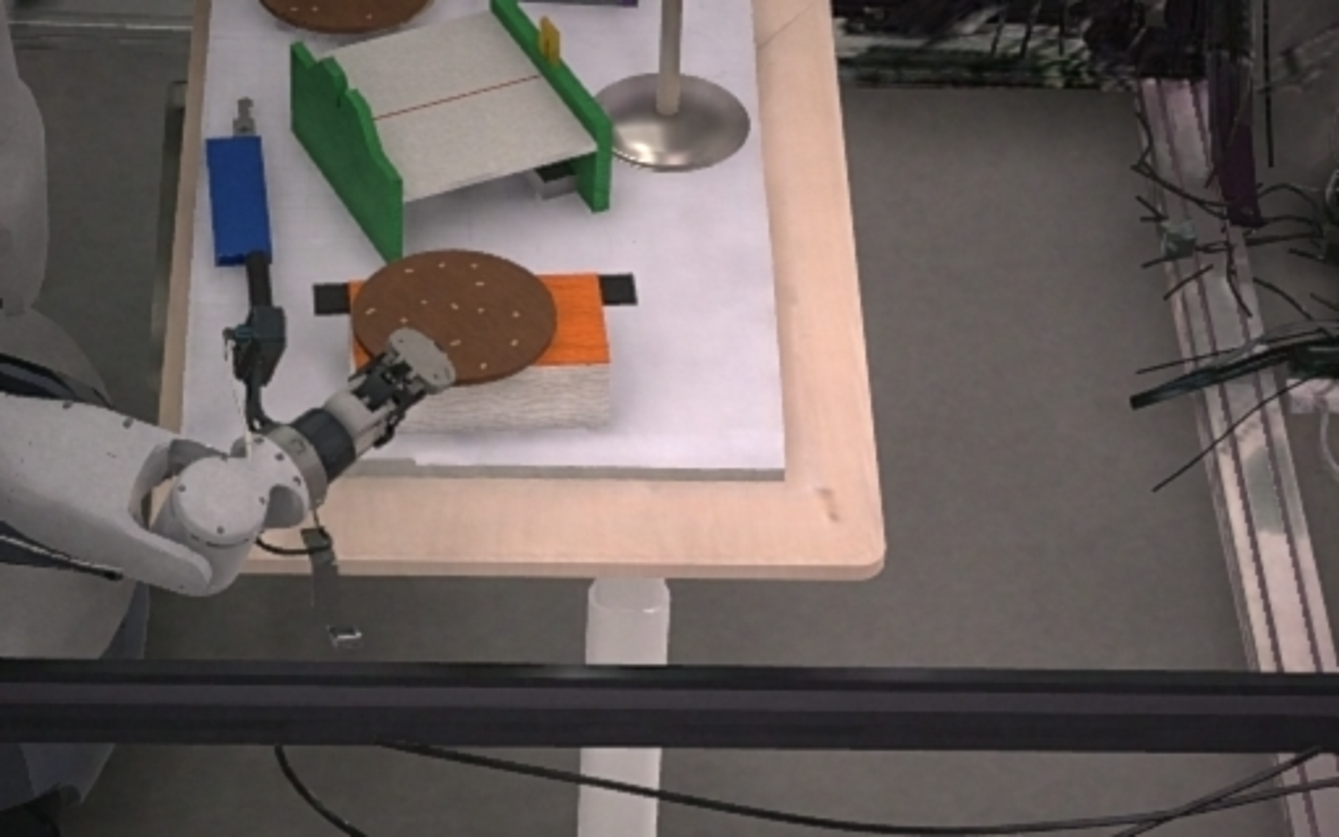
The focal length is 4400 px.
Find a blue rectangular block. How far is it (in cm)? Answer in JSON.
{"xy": [236, 176], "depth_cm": 388.1}
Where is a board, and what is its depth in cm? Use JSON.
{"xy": [372, 100], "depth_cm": 386.8}
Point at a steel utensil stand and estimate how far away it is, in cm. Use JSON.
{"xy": [683, 113], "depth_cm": 397.8}
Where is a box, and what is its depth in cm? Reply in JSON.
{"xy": [555, 398], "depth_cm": 363.9}
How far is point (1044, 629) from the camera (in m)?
4.445
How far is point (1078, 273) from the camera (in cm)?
488.6
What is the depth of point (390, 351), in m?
3.469
